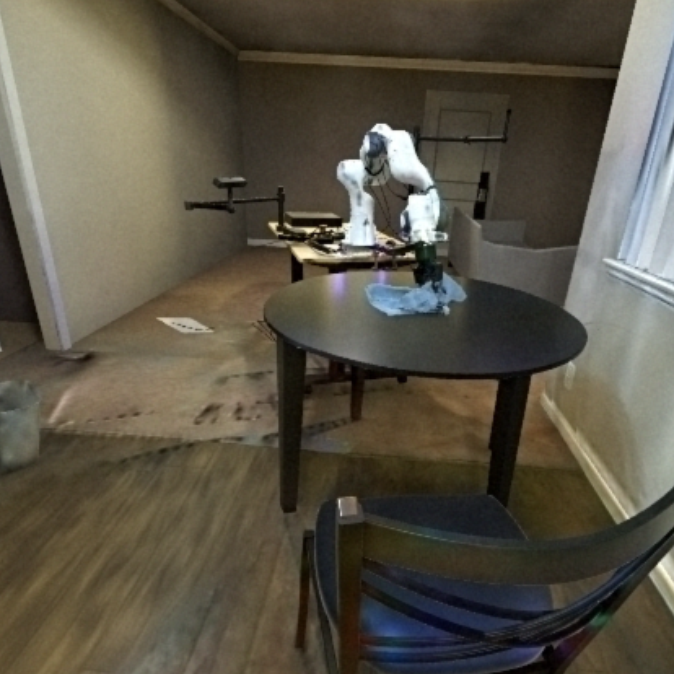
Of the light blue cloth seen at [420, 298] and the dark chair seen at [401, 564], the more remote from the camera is the light blue cloth.
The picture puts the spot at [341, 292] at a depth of 1.7 m.
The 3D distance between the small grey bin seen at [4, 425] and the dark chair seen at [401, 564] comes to 1.8 m.
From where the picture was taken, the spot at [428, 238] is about 1.5 m away.
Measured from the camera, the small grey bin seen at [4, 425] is 1.7 m away.
